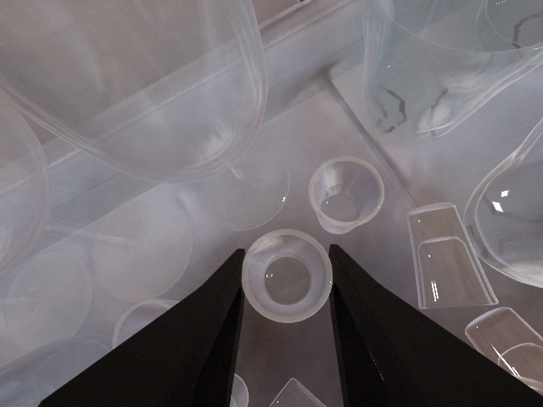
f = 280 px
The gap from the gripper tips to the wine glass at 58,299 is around 0.167 metres.
